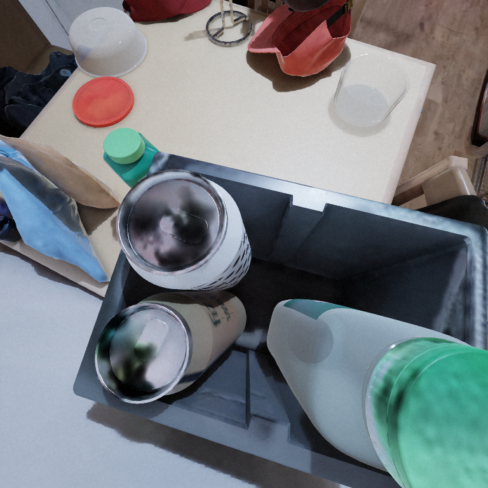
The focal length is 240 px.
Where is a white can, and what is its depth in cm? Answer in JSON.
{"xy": [160, 229], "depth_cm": 12.0}
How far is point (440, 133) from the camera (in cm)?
149.5
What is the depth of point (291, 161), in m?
0.570
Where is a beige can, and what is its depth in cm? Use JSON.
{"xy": [140, 354], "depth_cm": 11.5}
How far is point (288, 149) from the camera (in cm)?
58.0
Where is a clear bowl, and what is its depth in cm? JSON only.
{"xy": [366, 98], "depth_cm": 60.8}
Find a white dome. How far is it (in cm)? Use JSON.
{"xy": [94, 44], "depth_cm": 59.9}
